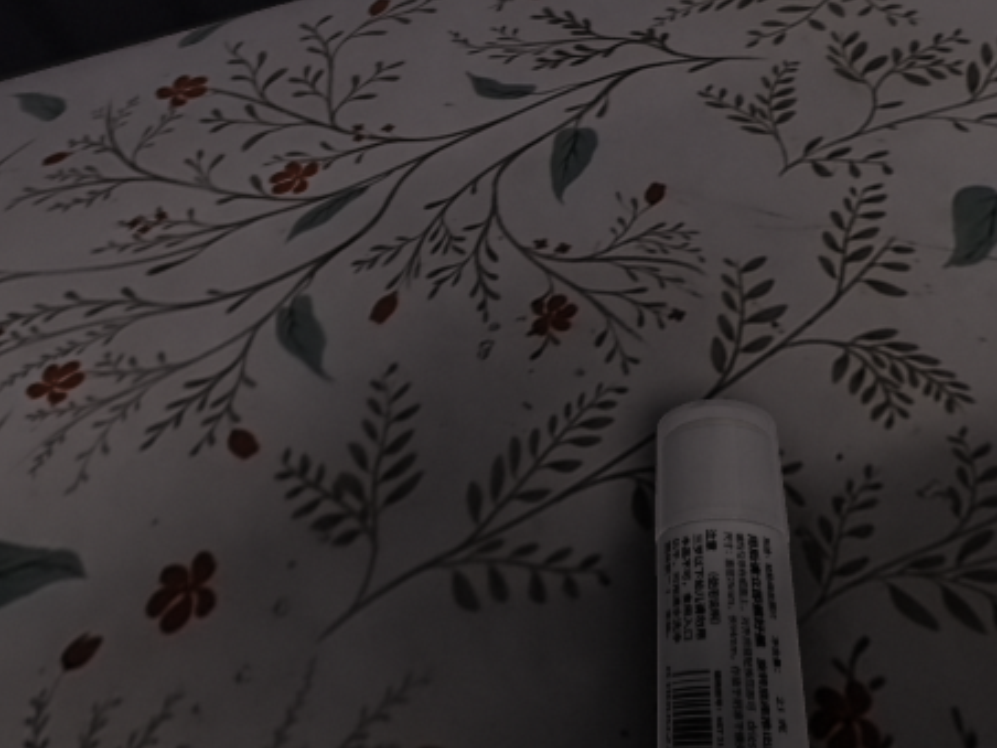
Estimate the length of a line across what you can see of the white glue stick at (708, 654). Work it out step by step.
Actual span ≈ 2.4 cm
Endpoints: (657, 654), (798, 654)
Apparent span = 798 - 657 = 141 px
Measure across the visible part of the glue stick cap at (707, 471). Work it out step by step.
Actual span ≈ 2.4 cm
Endpoints: (657, 471), (780, 471)
Apparent span = 780 - 657 = 123 px
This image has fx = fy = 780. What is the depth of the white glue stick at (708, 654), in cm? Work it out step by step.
Distance from the camera = focal length · actual span / apparent span = 780 · 2.4 / 141 = 13.3 cm
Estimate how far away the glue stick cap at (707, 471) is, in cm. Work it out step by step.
Distance from the camera = focal length · actual span / apparent span = 780 · 2.4 / 123 = 15.2 cm
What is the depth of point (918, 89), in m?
0.24
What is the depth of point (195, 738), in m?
0.16
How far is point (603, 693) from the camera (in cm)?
15.3
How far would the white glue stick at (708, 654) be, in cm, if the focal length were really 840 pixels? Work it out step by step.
Distance from the camera = focal length · actual span / apparent span = 840 · 2.4 / 141 = 14.3 cm
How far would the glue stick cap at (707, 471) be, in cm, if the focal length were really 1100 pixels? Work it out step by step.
Distance from the camera = focal length · actual span / apparent span = 1100 · 2.4 / 123 = 21.5 cm
